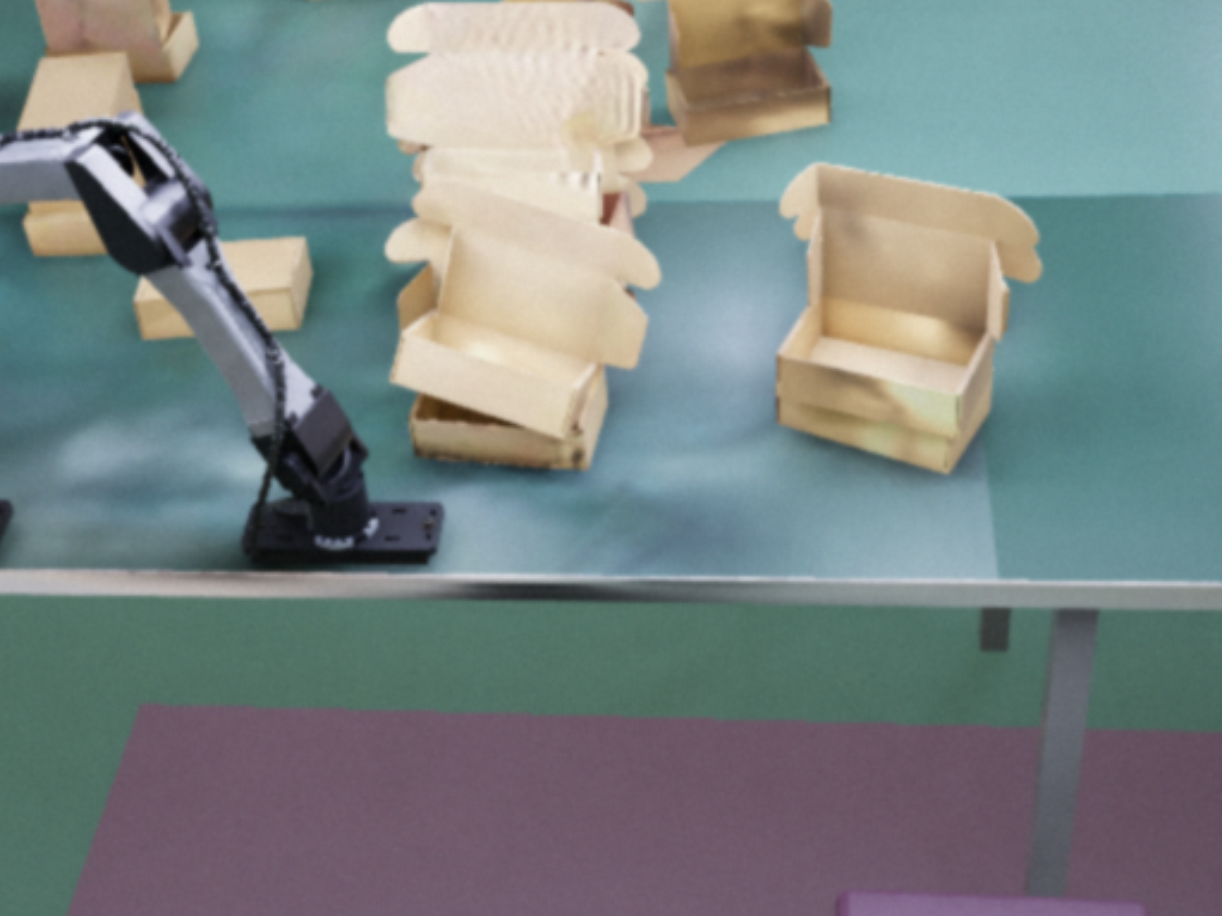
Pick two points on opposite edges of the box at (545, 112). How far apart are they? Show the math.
Physical size ≈ 27.0 cm
Edges: (388, 112), (640, 112)
Size in the image = 640 - 388 = 252 px
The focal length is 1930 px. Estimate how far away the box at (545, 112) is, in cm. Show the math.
Depth = focal length · physical size / size in the image = 1930 · 27.0 / 252 = 206.8 cm
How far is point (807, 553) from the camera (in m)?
1.857
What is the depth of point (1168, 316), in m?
2.075
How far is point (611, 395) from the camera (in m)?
2.082
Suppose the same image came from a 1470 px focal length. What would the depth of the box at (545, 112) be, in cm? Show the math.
Depth = focal length · physical size / size in the image = 1470 · 27.0 / 252 = 157.5 cm
